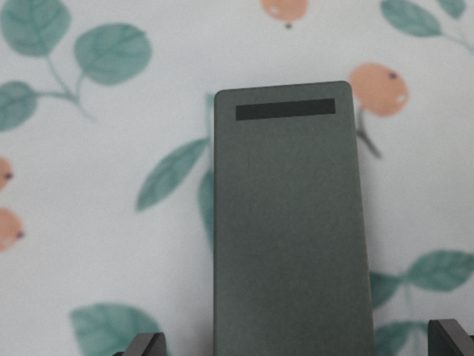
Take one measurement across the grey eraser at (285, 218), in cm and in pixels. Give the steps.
Physical size ≈ 4.5 cm
Edge pixels: (214, 218), (363, 218)
Size in pixels = 363 − 214 = 149 px
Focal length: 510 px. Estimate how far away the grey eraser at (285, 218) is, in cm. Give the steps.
Distance = focal length × physical size / size in pixels = 510 × 4.5 / 149 = 15.4 cm
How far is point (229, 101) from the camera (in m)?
0.17
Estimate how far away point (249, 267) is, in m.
0.15
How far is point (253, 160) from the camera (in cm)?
16.0
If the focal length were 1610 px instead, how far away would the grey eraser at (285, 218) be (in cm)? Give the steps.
Distance = focal length × physical size / size in pixels = 1610 × 4.5 / 149 = 48.6 cm
